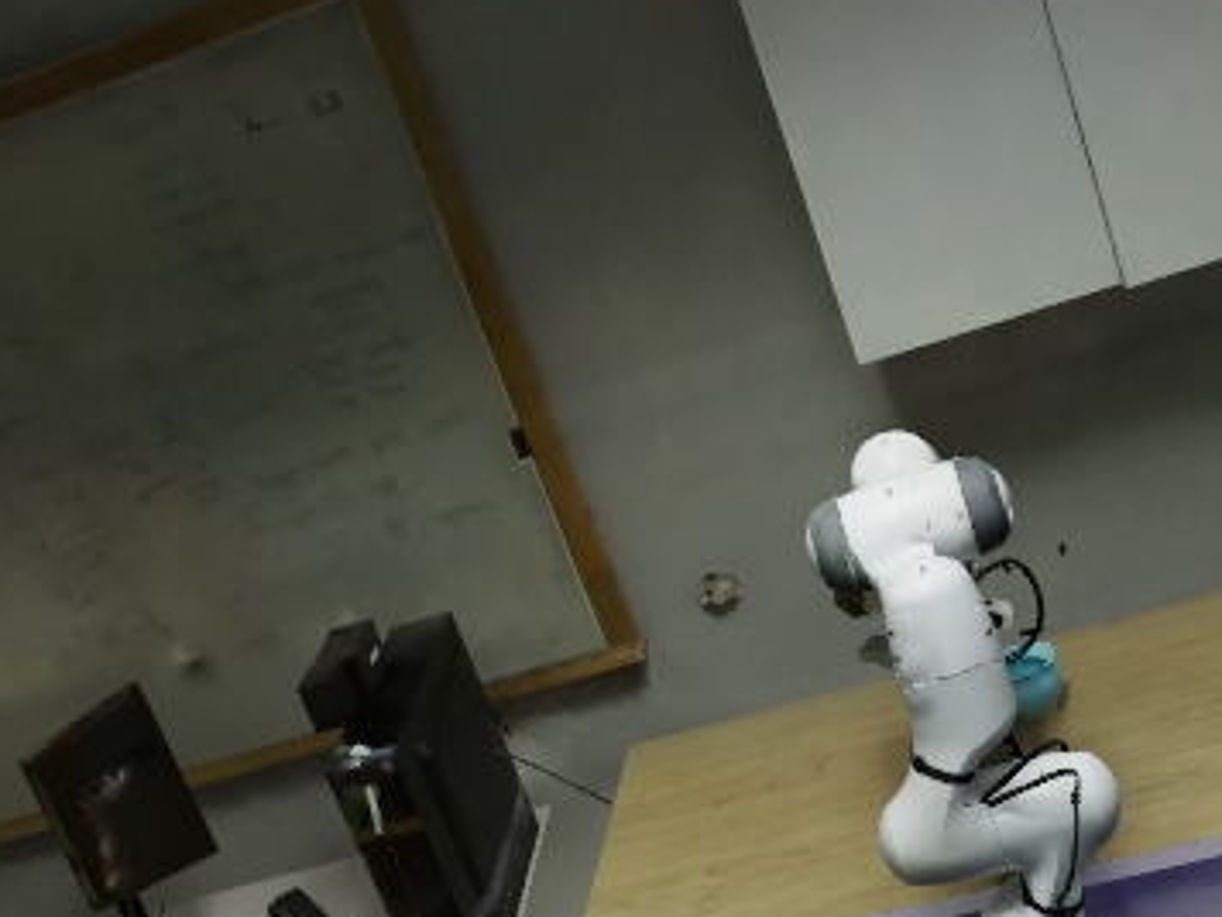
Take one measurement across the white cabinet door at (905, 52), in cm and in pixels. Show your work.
Actual size ≈ 37.2 cm
Edges: (772, 95), (1043, 9)
Size in pixels = sqrt((1043 - 772)^2 + (95 - 9)^2) = 284 px
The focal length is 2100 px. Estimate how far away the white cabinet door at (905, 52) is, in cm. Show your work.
Depth = focal length * actual size / size in pixels = 2100 * 37.2 / 284 = 275.1 cm
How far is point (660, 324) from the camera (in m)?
3.320
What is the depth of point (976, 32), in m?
2.792
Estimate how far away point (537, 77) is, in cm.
318.7
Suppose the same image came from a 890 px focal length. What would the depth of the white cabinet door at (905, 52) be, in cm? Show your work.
Depth = focal length * actual size / size in pixels = 890 * 37.2 / 284 = 116.6 cm
